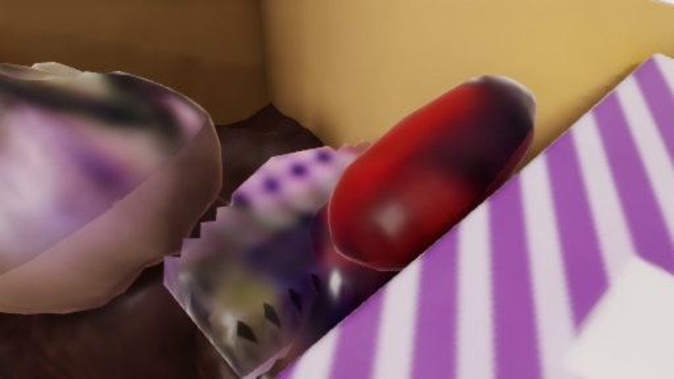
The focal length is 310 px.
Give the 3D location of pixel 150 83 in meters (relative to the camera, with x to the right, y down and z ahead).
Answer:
(-0.063, -0.036, 0.106)

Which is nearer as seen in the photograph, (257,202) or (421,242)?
(421,242)

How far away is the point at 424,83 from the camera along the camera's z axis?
0.541 feet

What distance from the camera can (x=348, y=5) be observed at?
0.591 feet

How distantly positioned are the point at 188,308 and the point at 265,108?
9.65 inches

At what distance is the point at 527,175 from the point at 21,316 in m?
0.196

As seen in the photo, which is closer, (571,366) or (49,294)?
(571,366)

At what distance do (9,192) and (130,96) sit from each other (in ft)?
0.135

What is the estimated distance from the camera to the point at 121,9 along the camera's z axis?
0.610 ft

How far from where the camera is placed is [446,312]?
5.3cm

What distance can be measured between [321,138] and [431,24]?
13.9 cm

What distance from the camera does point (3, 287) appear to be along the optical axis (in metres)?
0.089

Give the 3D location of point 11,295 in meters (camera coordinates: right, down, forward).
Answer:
(-0.096, 0.031, 0.092)

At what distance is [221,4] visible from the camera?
228mm

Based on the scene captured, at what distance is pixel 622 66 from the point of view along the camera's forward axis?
10.4 centimetres

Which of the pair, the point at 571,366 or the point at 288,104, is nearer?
the point at 571,366

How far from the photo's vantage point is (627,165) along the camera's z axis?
0.068m
